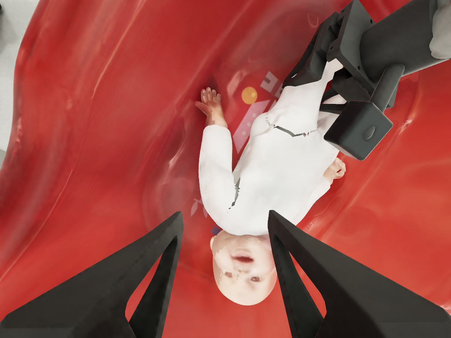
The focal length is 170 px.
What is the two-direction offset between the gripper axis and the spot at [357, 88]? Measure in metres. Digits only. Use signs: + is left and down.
[-0.141, -0.076]
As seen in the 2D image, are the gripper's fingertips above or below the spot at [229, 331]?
Above.
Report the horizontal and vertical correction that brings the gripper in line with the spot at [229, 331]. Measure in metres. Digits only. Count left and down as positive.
[-0.006, 0.290]
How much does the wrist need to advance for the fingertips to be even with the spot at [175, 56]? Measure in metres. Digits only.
0.114
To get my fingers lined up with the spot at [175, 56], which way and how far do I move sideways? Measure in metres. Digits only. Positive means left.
0.049
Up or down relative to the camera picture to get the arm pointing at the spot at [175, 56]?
up
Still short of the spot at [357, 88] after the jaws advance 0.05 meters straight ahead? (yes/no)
Yes.
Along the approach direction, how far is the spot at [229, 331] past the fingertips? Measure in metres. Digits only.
0.049
